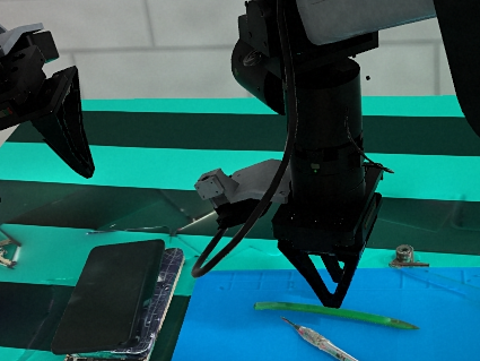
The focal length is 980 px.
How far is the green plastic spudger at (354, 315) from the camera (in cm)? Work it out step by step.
Real span ≈ 13.6 cm
Endpoints: (256, 303), (410, 323)
Span in the image = √((410 - 256)² + (323 - 303)²) = 155 px
Depth = focal length · real span / span in the image = 980 · 13.6 / 155 = 86.0 cm
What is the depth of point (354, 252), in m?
0.747
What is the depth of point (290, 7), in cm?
64.4
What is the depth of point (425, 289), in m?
0.856
